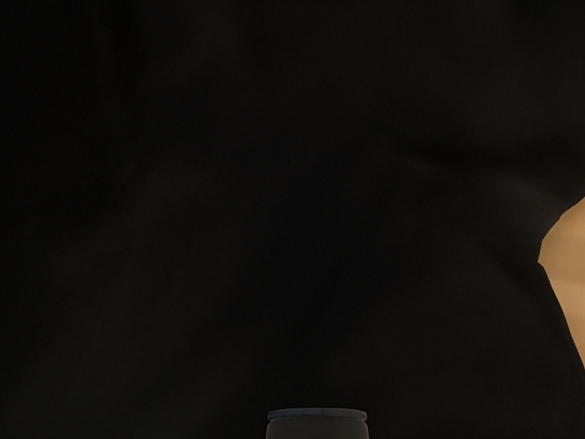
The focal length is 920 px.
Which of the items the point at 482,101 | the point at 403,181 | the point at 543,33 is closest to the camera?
the point at 403,181

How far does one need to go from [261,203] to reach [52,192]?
0.062m

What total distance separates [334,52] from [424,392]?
108 mm

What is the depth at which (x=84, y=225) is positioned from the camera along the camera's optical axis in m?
0.262

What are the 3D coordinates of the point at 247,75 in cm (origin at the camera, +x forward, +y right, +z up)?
(27.3, -1.3, 4.3)

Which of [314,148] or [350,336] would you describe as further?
[314,148]

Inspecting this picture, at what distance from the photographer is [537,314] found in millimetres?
206

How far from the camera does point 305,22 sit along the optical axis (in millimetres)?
278

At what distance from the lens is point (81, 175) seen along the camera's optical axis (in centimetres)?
26.7

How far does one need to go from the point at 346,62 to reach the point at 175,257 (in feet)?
0.249

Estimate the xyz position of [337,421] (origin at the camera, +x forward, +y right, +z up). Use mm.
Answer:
(173, 8, -38)

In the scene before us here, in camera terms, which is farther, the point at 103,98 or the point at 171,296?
the point at 103,98

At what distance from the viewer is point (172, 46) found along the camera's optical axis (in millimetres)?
278

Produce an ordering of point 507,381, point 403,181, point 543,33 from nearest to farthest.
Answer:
point 507,381 < point 403,181 < point 543,33

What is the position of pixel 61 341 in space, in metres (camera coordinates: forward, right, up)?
(0.249, -0.063, -0.033)

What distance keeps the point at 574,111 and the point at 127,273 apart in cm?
14.4

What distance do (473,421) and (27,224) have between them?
0.135 m

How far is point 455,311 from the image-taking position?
0.211 metres

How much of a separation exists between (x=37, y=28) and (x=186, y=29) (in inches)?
1.85

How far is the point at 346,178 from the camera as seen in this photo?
0.250 metres

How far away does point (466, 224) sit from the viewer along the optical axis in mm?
230

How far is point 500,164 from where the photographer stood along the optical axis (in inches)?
10.20

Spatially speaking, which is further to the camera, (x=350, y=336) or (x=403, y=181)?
(x=403, y=181)
